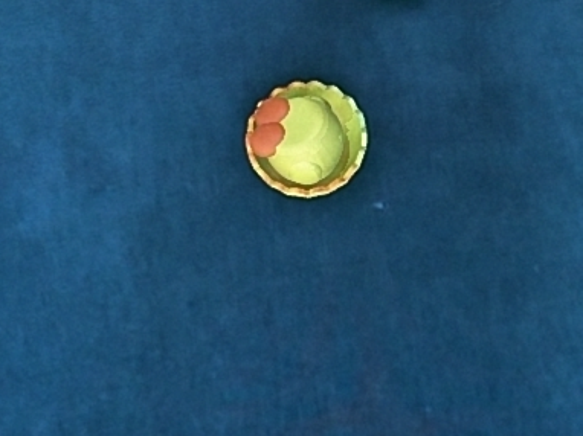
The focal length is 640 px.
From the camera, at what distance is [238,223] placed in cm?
25.5

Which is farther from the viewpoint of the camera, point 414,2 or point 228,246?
point 414,2

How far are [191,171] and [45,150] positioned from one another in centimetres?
6.1

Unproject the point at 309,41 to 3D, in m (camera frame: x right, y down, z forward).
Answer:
(0.008, -0.075, 0.276)

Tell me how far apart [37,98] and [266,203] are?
0.107 meters

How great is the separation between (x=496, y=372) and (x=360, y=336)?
0.171ft

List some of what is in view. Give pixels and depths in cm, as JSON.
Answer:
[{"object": "yellow toy duck", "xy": [286, 142], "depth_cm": 23.1}]

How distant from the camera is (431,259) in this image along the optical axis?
0.243 m

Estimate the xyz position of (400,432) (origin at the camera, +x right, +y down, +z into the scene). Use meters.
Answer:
(0.040, 0.078, 0.226)

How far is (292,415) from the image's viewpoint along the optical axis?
23.2 centimetres

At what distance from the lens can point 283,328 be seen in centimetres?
24.1

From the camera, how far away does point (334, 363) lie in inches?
9.27

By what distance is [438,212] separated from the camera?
0.814 feet

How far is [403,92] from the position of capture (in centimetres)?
26.5

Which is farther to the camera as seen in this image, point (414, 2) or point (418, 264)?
point (414, 2)

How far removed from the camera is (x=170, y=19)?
11.24 inches

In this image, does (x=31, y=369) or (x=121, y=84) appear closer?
(x=31, y=369)

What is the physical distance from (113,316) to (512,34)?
0.199m
